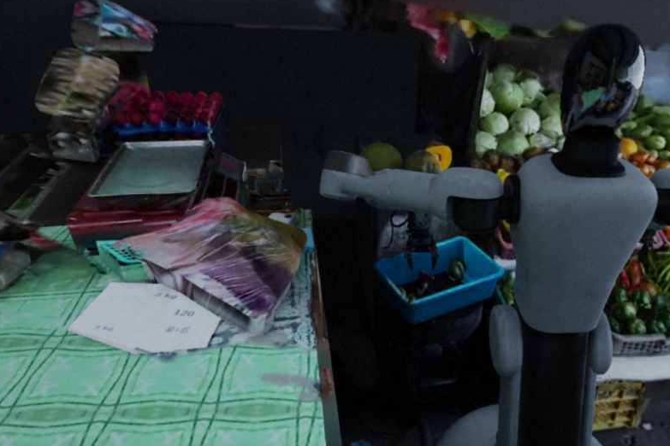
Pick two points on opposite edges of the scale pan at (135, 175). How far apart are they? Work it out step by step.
True span ≈ 24.4 cm
Edges: (99, 175), (201, 173)
Apparent span = √((201 − 99)² + (175 − 173)²) = 102 px
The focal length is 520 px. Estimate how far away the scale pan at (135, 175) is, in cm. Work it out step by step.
Distance = focal length × true span / apparent span = 520 × 24.4 / 102 = 124.4 cm
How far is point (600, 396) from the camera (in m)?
1.746
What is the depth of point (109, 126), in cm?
195.8
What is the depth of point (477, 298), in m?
1.686
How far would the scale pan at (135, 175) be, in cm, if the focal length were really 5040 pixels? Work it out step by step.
Distance = focal length × true span / apparent span = 5040 × 24.4 / 102 = 1205.6 cm
